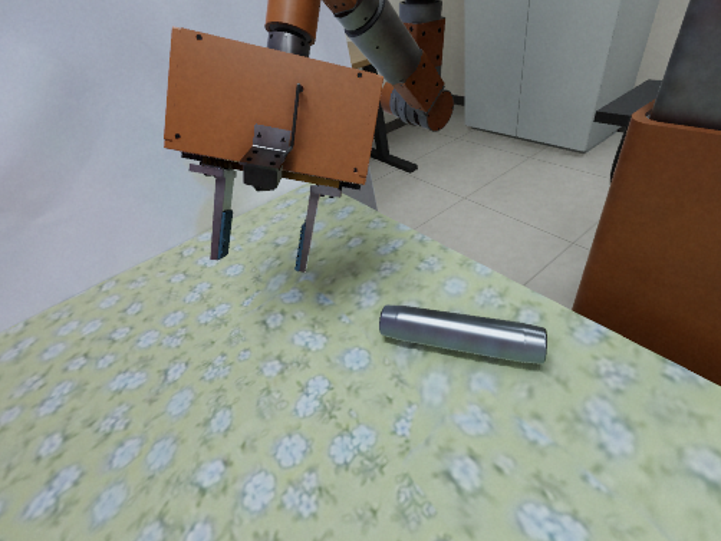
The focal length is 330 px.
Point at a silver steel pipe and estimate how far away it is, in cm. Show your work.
Position in the image: (487, 340)
Edge pixels: (380, 316), (547, 347)
Size in pixels = sqrt((547 - 380)^2 + (347 - 316)^2) = 170 px
Real size: about 13.8 cm
Depth = focal length * real size / size in pixels = 330 * 13.8 / 170 = 26.8 cm
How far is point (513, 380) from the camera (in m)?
0.269
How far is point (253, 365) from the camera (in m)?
0.323
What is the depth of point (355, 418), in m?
0.267
